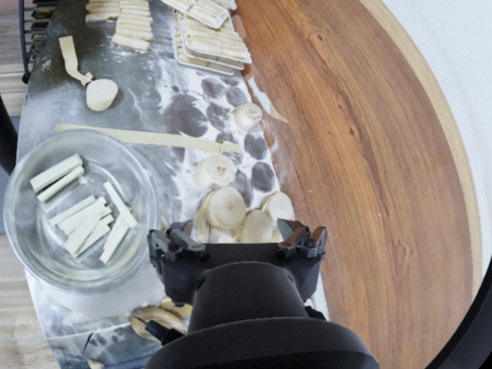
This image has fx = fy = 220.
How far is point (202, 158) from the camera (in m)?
0.482
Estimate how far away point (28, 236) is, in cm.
22.0
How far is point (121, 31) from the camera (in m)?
0.439
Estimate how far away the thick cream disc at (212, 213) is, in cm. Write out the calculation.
Actual span ~ 11.1 cm
Edge pixels: (195, 223), (243, 198)
Span in the image = sqrt((243 - 195)**2 + (223 - 198)**2) = 54 px
Distance = focal length * actual span / span in the image = 220 * 11.1 / 54 = 45.2 cm
